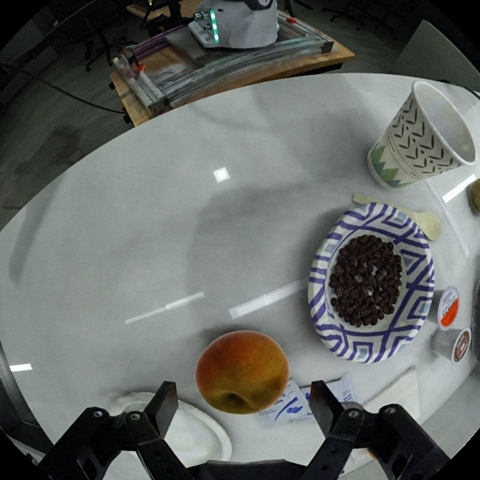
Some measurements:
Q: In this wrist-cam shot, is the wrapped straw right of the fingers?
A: Yep.
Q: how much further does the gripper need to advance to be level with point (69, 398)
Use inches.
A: 2.4
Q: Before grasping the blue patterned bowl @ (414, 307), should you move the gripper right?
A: Yep.
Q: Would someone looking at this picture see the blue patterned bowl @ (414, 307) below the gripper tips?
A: Nope.
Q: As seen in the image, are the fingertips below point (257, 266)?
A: Yep.
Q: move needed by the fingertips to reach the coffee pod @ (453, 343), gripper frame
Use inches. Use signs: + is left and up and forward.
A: [-9.9, -0.8, +0.7]
